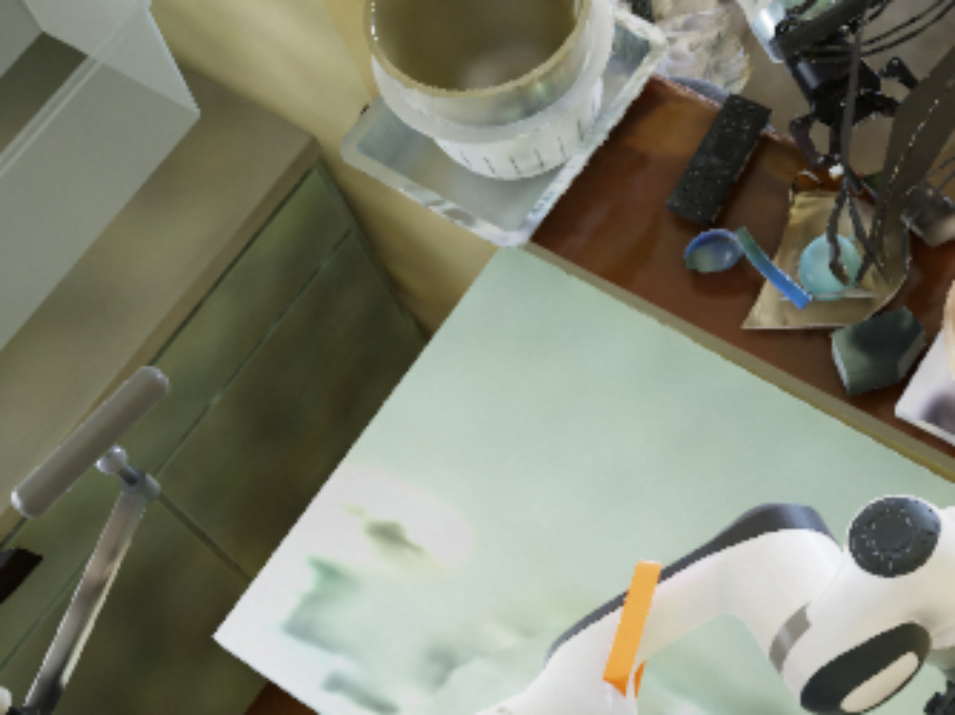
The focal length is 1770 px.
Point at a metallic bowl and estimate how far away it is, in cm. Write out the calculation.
Location: (453, 12)
Edges: (363, 20), (588, 20)
Apparent size = 588 − 363 = 225 px
True size ≈ 24.0 cm
Depth = focal length × true size ÷ apparent size = 1770 × 24.0 ÷ 225 = 188.8 cm
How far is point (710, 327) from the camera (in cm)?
191.3
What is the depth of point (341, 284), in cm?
251.6
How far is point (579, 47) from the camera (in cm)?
185.8
